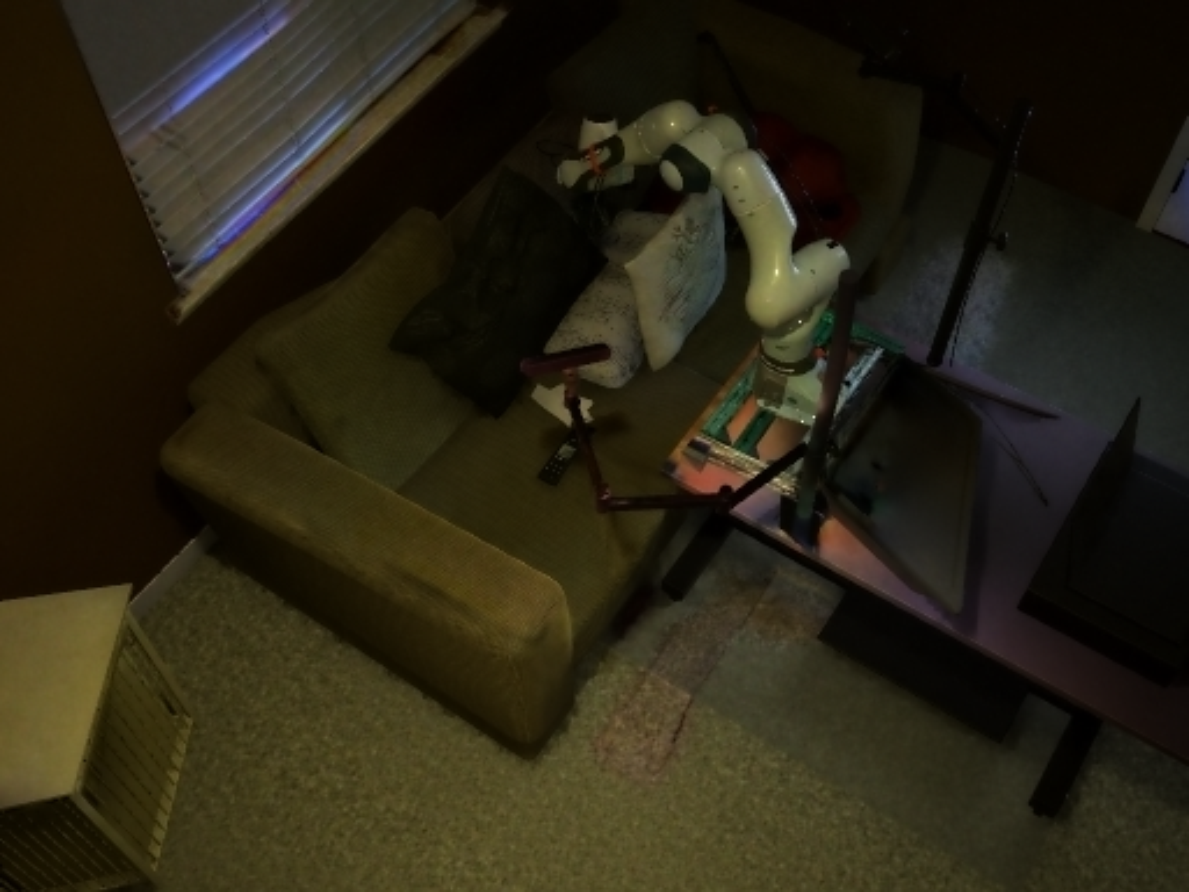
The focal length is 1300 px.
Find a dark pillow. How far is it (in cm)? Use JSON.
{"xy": [493, 279], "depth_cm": 302.9}
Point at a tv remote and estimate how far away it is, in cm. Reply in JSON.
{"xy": [572, 444], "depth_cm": 326.8}
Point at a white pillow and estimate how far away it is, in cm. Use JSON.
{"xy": [688, 263], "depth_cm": 323.8}
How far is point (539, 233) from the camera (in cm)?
308.5
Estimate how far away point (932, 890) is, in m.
3.062
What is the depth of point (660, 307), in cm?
323.4
